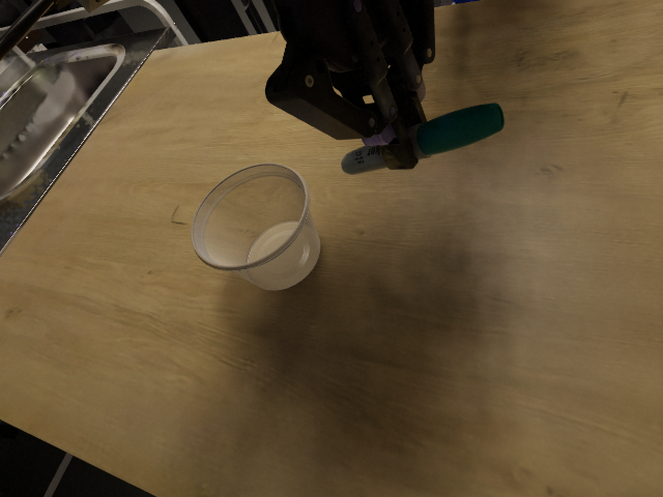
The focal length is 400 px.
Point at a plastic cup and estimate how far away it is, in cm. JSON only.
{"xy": [231, 228], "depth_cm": 41.2}
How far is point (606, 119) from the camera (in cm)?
37.7
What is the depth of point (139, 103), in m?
0.69
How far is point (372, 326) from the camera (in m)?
0.35
